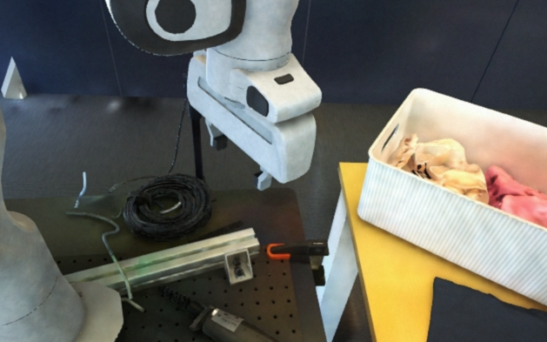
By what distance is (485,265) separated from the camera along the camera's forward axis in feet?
2.346

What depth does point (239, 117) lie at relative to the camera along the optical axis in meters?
0.465

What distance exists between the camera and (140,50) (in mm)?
2274

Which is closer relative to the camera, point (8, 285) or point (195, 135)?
point (8, 285)

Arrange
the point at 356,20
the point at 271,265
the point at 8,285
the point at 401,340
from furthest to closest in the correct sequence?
the point at 356,20 > the point at 271,265 > the point at 401,340 > the point at 8,285

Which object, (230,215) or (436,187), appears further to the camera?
(230,215)

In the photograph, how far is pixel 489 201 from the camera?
82.6 centimetres

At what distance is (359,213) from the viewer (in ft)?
2.669

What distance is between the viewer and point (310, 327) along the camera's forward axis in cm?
65.2

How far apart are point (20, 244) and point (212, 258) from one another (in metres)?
0.316

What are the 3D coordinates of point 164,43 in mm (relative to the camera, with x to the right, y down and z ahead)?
(-90, -105, 338)

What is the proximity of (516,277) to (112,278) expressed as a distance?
2.152ft

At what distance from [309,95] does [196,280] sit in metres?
0.412

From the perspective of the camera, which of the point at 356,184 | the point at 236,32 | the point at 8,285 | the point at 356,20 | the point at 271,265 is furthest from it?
the point at 356,20

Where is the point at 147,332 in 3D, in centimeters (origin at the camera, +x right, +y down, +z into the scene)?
(-18.9, 24.3, 61.3)

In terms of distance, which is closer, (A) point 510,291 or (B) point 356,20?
(A) point 510,291

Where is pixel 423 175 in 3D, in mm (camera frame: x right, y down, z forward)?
(316, 9, 877)

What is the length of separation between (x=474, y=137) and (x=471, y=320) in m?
0.399

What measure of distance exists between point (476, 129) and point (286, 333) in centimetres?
58.4

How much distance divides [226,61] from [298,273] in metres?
0.441

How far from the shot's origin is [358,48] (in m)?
2.302

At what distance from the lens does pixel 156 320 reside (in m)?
0.628

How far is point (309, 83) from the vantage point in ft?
1.362
